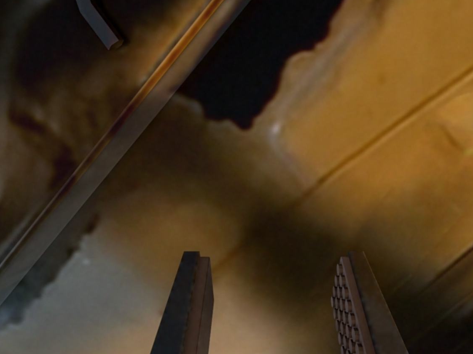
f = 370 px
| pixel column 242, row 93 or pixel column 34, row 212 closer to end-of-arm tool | pixel column 242, row 93 |
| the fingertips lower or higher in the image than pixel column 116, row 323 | higher |
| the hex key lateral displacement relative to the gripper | 0.058 metres left |
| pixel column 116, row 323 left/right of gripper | left |
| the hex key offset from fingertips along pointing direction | 0.055 metres |
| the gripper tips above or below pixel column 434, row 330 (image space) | above |
